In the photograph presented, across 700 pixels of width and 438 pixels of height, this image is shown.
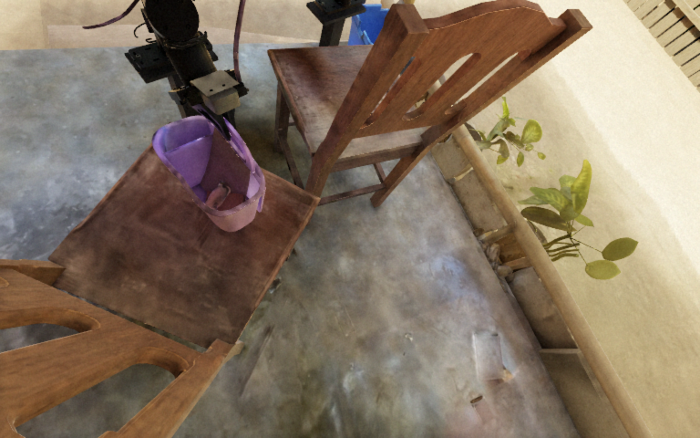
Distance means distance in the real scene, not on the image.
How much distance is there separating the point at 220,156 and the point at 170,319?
348 mm

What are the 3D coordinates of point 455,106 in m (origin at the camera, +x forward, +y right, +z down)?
(0.817, 0.287, -0.307)

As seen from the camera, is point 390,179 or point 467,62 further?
point 390,179

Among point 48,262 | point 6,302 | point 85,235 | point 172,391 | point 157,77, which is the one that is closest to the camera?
point 172,391

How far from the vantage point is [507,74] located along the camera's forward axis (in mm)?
670

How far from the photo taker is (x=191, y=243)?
26.65 inches

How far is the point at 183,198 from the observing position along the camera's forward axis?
0.708m

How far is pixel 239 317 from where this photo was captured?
2.127 feet

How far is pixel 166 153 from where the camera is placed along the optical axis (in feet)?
1.783

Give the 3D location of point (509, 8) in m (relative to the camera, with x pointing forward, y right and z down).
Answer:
(0.436, 0.232, -0.306)

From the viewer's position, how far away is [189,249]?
67.1 cm

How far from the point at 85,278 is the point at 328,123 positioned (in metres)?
0.691

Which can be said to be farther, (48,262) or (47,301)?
(48,262)

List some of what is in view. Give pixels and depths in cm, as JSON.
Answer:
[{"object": "pink plastic caddy", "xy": [183, 141], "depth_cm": 60.5}, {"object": "wooden chair", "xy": [377, 125], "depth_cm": 73.3}, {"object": "crumpled brown scrap", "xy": [220, 189], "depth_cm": 62.3}]

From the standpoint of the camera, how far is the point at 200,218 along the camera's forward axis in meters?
0.702

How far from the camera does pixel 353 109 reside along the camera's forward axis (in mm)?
579

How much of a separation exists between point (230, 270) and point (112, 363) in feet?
1.076

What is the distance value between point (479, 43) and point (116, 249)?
2.652ft
